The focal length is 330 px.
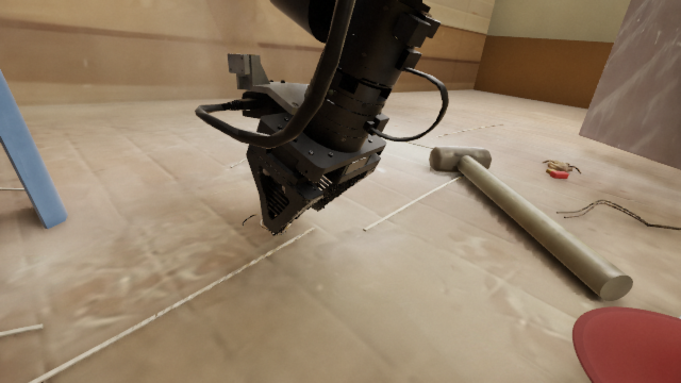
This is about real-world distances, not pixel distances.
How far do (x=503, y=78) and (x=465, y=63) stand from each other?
245 millimetres

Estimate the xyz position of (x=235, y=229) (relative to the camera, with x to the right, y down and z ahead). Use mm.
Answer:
(-106, 38, 339)

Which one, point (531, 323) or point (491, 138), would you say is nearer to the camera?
point (531, 323)

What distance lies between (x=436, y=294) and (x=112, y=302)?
0.245 metres

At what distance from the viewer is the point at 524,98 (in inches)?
72.69

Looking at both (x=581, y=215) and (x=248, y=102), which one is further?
(x=581, y=215)

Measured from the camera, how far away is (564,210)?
0.464 meters

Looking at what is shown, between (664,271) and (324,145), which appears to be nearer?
(324,145)

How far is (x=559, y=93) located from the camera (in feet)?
5.669

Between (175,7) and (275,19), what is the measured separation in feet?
0.946

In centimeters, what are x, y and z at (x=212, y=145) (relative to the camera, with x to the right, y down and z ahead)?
(-22.3, -8.0, 58.0)

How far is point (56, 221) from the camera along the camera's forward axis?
1.032 ft

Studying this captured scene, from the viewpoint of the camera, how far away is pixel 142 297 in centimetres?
24.3

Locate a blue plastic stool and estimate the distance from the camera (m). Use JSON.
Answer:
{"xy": [38, 173], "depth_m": 0.295}

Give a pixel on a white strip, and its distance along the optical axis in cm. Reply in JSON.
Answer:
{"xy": [118, 336], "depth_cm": 20.8}

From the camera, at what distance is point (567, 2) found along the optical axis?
1.623 meters

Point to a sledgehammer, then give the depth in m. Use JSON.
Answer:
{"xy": [557, 237], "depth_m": 0.336}

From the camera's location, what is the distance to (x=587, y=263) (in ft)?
0.980

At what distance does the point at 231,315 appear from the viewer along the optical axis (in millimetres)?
235

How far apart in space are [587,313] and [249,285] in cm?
21.7
